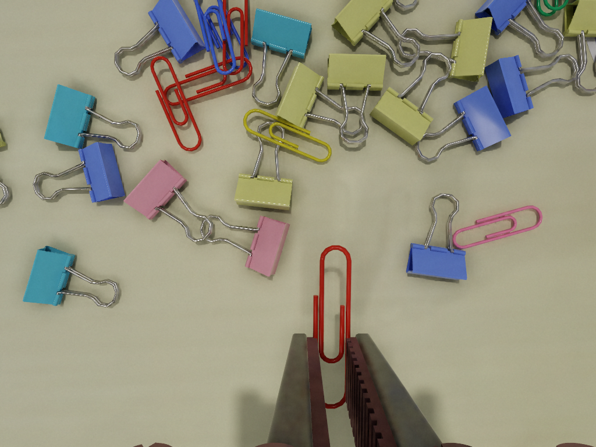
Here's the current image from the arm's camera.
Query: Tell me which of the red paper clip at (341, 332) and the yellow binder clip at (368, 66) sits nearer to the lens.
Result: The red paper clip is nearer.
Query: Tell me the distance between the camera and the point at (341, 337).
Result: About 0.12 m.
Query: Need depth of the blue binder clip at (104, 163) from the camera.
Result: It's roughly 0.14 m from the lens.
